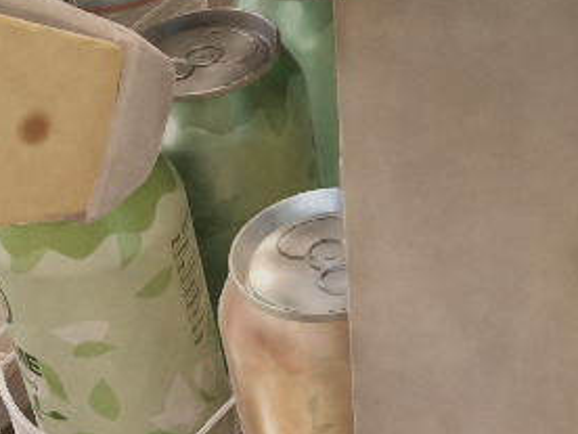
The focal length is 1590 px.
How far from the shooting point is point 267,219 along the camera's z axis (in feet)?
1.453

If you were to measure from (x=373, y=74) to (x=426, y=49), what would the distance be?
0.010m

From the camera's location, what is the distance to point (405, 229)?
9.33 inches

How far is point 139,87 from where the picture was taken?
0.239 metres

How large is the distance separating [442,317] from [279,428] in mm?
194

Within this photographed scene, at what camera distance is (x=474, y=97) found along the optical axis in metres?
0.219

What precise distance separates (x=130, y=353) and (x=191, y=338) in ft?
0.076

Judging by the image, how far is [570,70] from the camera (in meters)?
0.208

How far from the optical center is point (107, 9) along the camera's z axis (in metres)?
0.595

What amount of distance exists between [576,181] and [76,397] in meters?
0.303

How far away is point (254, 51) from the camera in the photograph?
1.701ft

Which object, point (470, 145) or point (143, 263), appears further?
point (143, 263)

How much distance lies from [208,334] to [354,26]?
29.3 cm

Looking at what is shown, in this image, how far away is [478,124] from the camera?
22.0 centimetres

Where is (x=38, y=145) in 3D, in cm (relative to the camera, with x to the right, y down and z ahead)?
(-3.6, -1.0, 22.9)

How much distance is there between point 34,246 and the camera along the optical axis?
0.462m

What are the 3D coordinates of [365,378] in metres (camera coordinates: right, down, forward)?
(0.012, 0.026, 0.256)

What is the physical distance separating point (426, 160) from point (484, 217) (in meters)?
0.011

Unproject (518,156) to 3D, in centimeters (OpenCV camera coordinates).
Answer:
(3.1, -0.8, 21.9)
